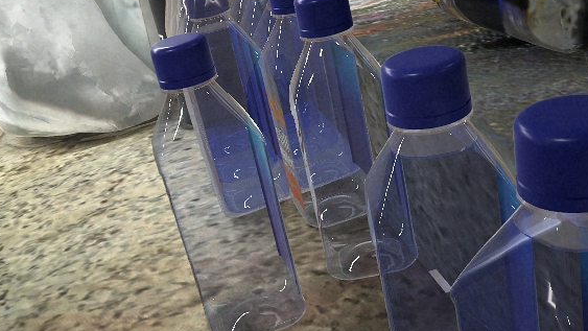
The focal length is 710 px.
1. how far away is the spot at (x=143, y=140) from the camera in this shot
Roughly 78.8 cm
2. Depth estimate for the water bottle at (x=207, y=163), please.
Roughly 37.0 cm
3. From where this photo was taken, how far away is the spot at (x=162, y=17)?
Roughly 73.9 cm
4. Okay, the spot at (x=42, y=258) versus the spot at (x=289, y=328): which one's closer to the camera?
The spot at (x=289, y=328)
